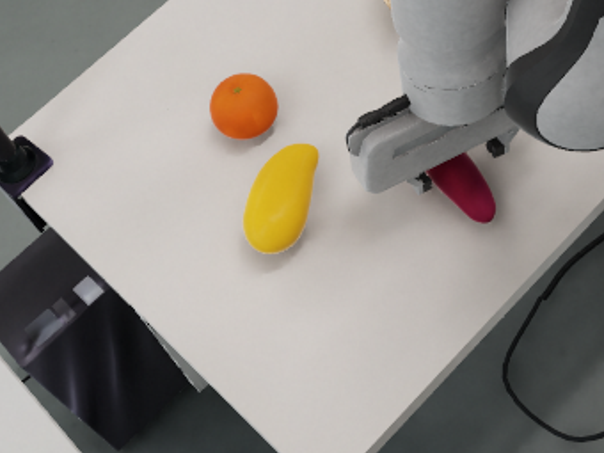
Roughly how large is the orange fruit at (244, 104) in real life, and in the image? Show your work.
Physical size ≈ 7.6 cm
Edge pixels: (218, 131), (268, 81)
Size in pixels = √((268 - 218)² + (131 - 81)²) = 71 px
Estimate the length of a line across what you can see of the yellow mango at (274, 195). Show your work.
Physical size ≈ 6.1 cm
Edge pixels: (250, 191), (310, 203)
Size in pixels = √((310 - 250)² + (203 - 191)²) = 61 px
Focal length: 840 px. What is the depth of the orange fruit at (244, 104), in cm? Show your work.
Distance = focal length · physical size / size in pixels = 840 · 7.6 / 71 = 89.9 cm
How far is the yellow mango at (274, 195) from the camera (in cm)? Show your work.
Distance = focal length · physical size / size in pixels = 840 · 6.1 / 61 = 84.0 cm
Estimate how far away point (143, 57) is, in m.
1.08
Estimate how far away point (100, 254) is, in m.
0.93
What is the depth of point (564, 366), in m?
1.45
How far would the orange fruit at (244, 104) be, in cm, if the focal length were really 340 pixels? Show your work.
Distance = focal length · physical size / size in pixels = 340 · 7.6 / 71 = 36.4 cm
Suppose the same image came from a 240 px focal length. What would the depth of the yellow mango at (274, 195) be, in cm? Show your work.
Distance = focal length · physical size / size in pixels = 240 · 6.1 / 61 = 24.0 cm
